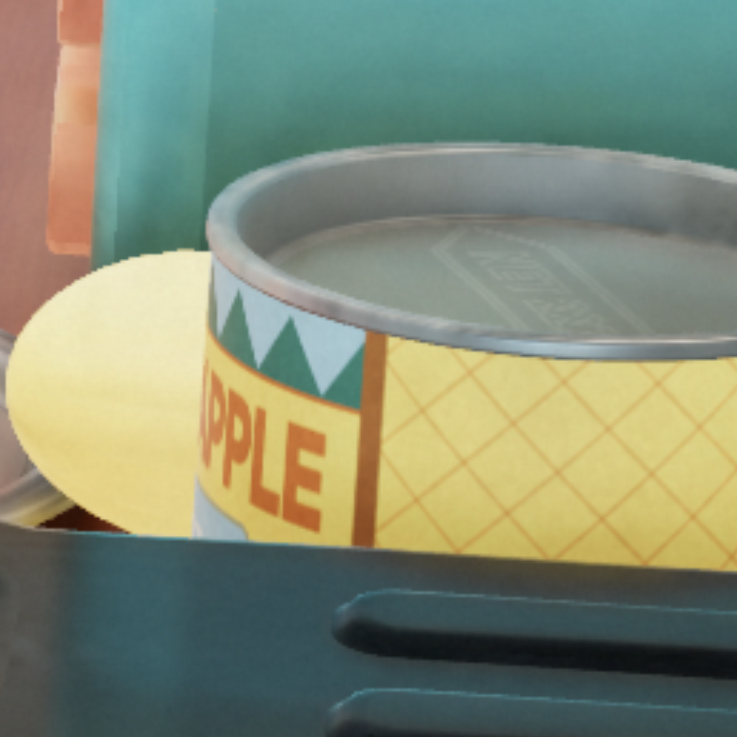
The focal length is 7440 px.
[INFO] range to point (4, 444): 788mm
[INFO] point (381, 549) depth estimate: 638mm
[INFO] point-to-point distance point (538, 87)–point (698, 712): 196mm
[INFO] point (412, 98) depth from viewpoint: 788mm
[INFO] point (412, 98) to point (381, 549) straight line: 156mm
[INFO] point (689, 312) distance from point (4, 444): 119mm
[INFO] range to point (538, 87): 788mm
